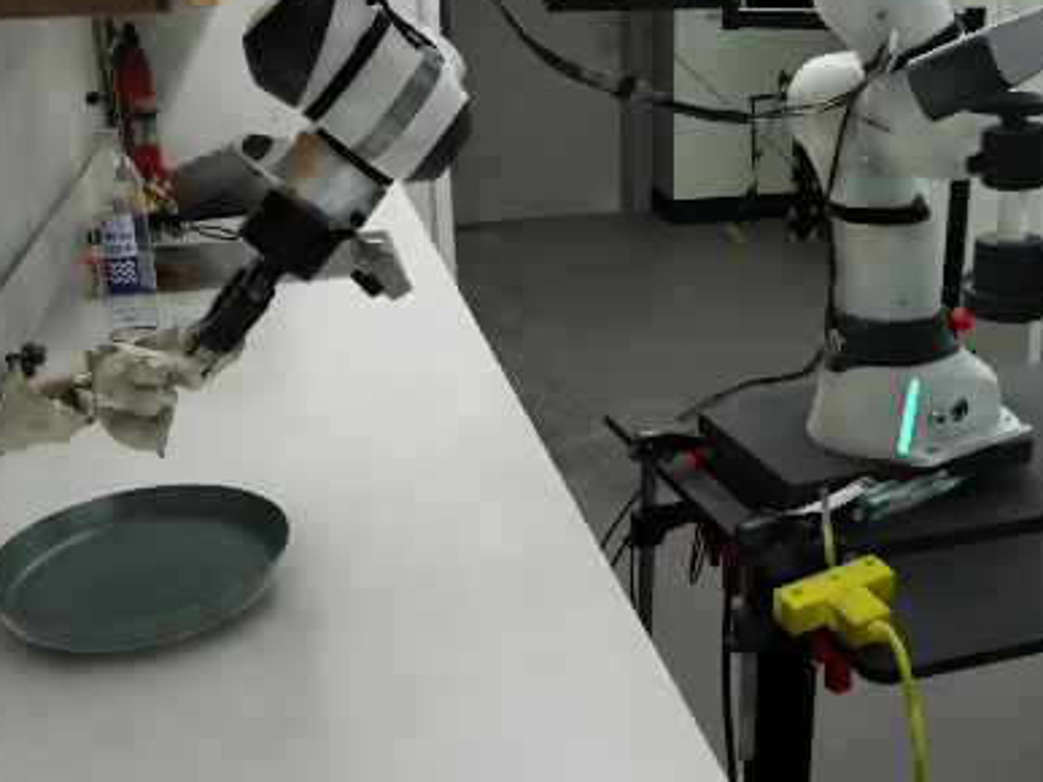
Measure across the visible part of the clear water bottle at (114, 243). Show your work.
Real span ≈ 7.3 cm
Edge pixels: (94, 246), (150, 238)
Span in pixels = sqrt((150 - 94)^2 + (246 - 238)^2) = 57 px
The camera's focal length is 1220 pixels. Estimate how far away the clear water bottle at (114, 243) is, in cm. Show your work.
Depth = focal length * real span / span in pixels = 1220 * 7.3 / 57 = 156.2 cm
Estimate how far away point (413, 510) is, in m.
1.201
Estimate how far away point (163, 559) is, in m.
1.099
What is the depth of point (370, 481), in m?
1.267
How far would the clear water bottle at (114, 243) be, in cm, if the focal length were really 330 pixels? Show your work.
Depth = focal length * real span / span in pixels = 330 * 7.3 / 57 = 42.3 cm
